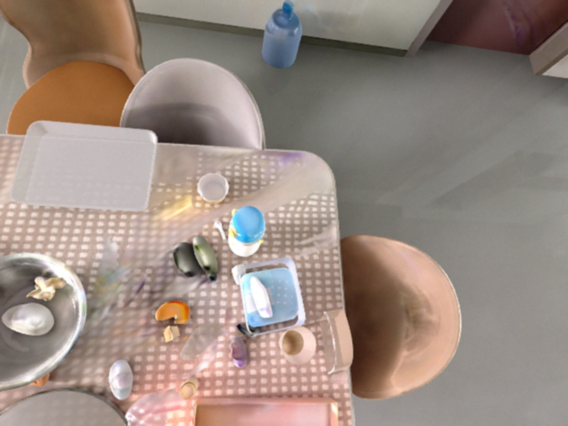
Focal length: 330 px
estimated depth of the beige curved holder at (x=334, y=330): 72.5 cm
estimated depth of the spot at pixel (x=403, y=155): 189.8 cm
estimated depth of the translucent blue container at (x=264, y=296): 71.6 cm
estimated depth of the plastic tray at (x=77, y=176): 82.7 cm
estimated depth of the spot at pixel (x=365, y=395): 83.7 cm
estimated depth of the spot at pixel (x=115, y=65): 128.8 cm
